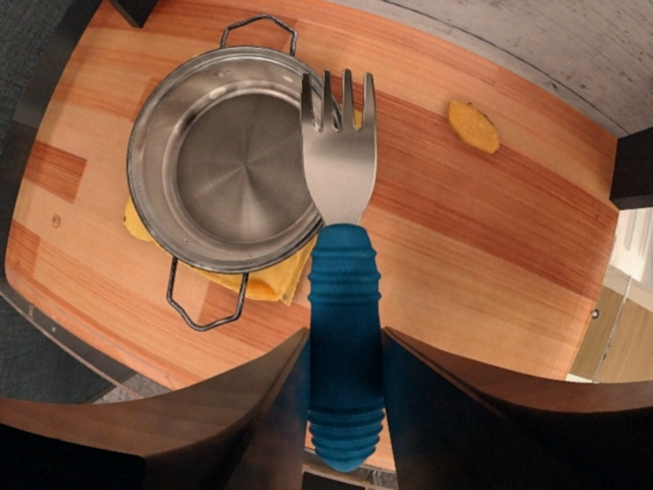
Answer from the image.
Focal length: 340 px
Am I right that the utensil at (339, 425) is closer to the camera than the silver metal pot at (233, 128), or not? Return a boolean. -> True
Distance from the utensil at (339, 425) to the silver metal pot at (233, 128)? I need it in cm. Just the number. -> 14.1
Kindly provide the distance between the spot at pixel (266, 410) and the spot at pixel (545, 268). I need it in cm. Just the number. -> 18.5
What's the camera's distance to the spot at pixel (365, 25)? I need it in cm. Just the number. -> 16.6
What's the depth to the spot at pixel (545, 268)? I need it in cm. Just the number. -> 16.5
